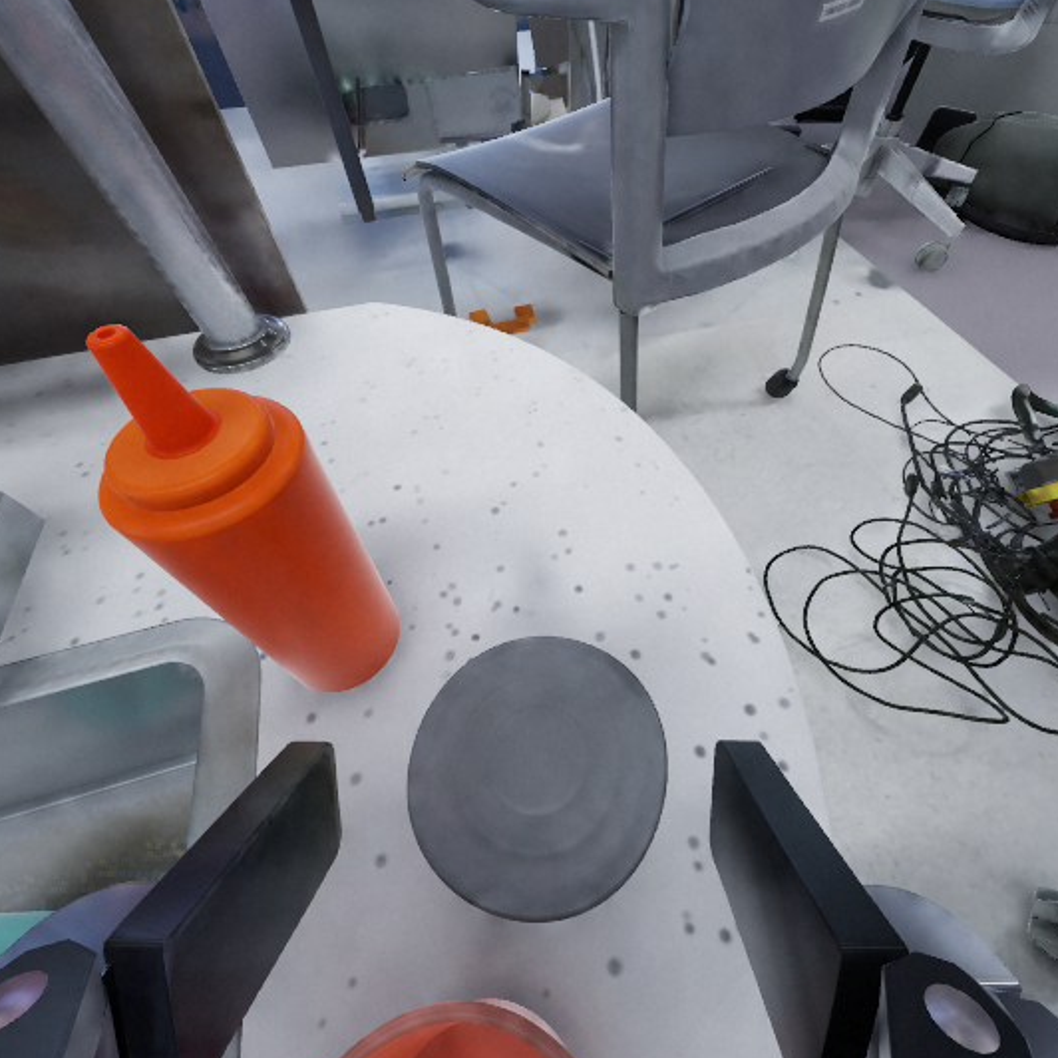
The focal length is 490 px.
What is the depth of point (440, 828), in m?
0.075
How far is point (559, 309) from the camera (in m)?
1.230
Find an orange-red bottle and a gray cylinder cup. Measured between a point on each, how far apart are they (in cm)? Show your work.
Orange-red bottle: pixel (319, 603), depth ≈ 10.9 cm
Gray cylinder cup: pixel (565, 736), depth ≈ 8.2 cm
Offset in the image plane ≈ 5.7 cm
Depth offset = 10.9 - 8.2 = 2.7 cm
Total distance = √(offset in the image plane² + depth offset²) = √(5.7² + 2.7²) = 6.3 cm
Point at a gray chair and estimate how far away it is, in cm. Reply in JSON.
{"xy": [635, 193], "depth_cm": 44.2}
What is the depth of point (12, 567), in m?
0.168
